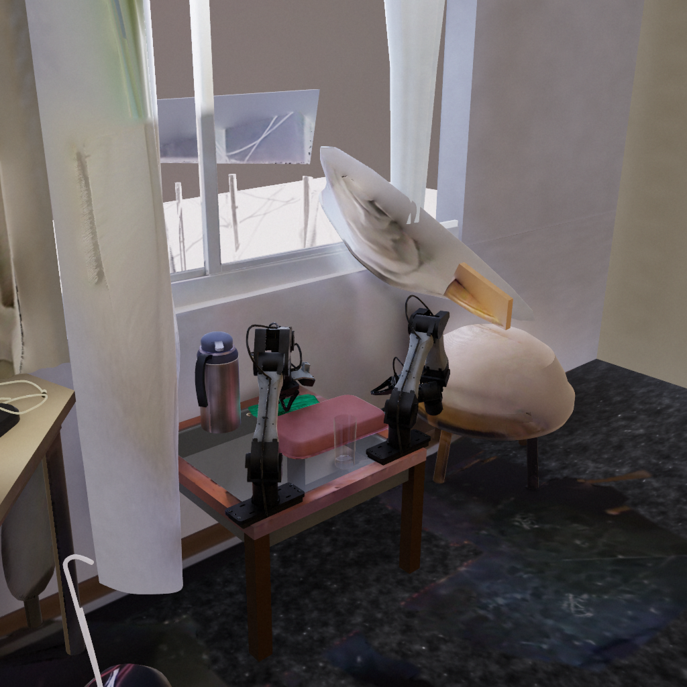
**How far is the steel flask at (x=226, y=382) from me, looking through this camera?
(a) 120cm
(b) 228cm**
(b)

**I need to know which is nearer the camera, pixel (x=131, y=586) or the round chair at (x=516, y=377).
(a) the round chair at (x=516, y=377)
(b) pixel (x=131, y=586)**
(b)

**Quick one: depth of the clear drinking glass at (x=342, y=436)?
(a) 211cm
(b) 101cm**
(a)

**the camera and the curtain at (x=82, y=51) less than 300cm apart?
(a) No
(b) Yes**
(b)

**I need to know: is pixel (x=15, y=571) over 100cm from the camera?
(a) No
(b) Yes**
(b)

**At what distance from the camera does pixel (x=478, y=336) appear?
(a) 280cm
(b) 424cm
(c) 185cm**
(a)

**Give the depth of pixel (x=403, y=440) relative to the camera.
(a) 220cm
(b) 142cm
(c) 92cm**
(a)

